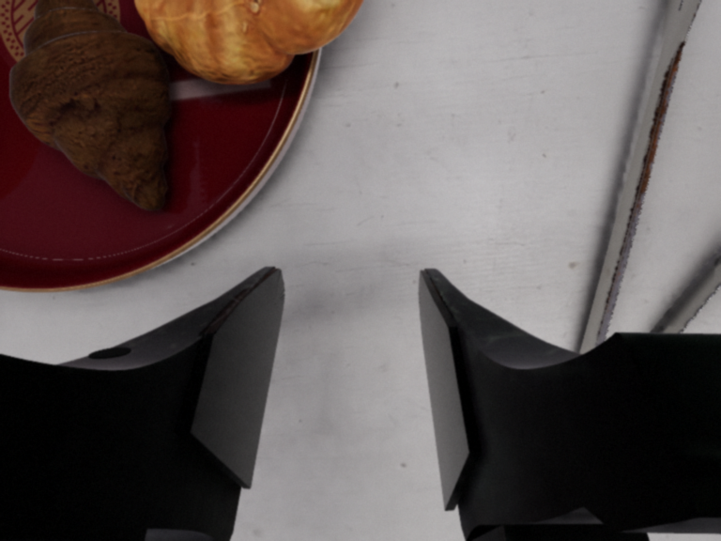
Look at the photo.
What's the z-distance of the spot at pixel <346, 266> from the camera in cm? Answer: Measured from the camera, the spot at pixel <346, 266> is 24.8 centimetres away.
What's the z-distance of the spot at pixel <459, 119> from the camera in cm? Answer: Measured from the camera, the spot at pixel <459, 119> is 24.0 centimetres away.
What's the z-distance of the brown croissant at pixel <58, 80> from the camera in cm? Answer: Measured from the camera, the brown croissant at pixel <58, 80> is 19.2 centimetres away.
What's the z-distance of the spot at pixel <491, 290> from the camera in cm? Answer: Measured from the camera, the spot at pixel <491, 290> is 24.4 centimetres away.
What's the z-distance of the spot at pixel <370, 111> from the camera in cm? Answer: Measured from the camera, the spot at pixel <370, 111> is 24.2 centimetres away.
What's the z-distance of the spot at pixel <411, 217> from the camera in cm? Answer: Measured from the camera, the spot at pixel <411, 217> is 24.4 centimetres away.
Need depth of the spot at pixel <420, 149> from the camera. Answer in cm. Answer: The z-distance from the camera to the spot at pixel <420, 149> is 24.2 centimetres.
